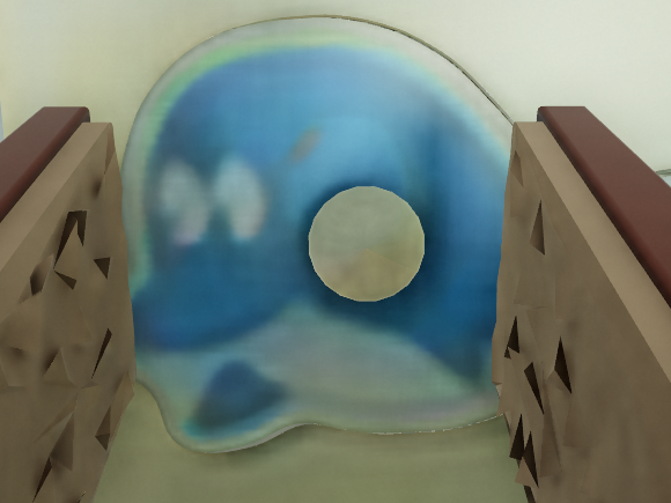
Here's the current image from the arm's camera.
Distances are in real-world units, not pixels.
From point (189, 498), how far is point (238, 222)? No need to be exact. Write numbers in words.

three centimetres

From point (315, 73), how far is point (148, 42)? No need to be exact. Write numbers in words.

two centimetres

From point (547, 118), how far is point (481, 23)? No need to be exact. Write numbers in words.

four centimetres

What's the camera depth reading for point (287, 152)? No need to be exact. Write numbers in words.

ten centimetres

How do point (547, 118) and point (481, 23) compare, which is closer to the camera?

point (547, 118)

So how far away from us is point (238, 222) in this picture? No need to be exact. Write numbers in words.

eleven centimetres

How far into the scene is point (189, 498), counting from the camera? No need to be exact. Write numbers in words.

eleven centimetres

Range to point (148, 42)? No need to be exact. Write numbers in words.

ten centimetres

